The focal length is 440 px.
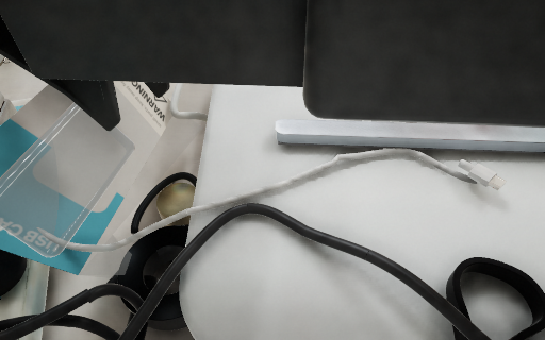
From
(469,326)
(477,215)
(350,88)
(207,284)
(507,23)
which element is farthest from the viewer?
(477,215)

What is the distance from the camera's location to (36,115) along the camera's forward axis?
0.25 m

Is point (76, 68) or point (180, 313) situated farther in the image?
point (180, 313)

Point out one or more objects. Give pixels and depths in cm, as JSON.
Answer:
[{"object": "cable tie", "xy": [456, 298], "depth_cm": 19.0}]

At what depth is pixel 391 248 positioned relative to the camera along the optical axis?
0.728ft

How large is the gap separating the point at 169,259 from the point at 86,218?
2.37 inches

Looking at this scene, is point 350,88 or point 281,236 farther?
point 281,236

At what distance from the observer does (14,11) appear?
15.7 cm

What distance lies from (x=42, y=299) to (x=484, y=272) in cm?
24.7

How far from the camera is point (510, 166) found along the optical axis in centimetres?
25.4

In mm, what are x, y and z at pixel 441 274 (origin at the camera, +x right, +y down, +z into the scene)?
(82, 51, 212)

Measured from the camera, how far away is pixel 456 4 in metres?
0.12

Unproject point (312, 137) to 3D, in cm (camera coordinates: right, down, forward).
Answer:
(2.4, -2.0, 26.2)

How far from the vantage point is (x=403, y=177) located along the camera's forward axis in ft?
0.82

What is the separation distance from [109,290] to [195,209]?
0.06m

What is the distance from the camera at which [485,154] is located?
0.26m

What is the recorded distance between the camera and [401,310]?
20.1 centimetres

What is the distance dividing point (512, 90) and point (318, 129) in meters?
0.14
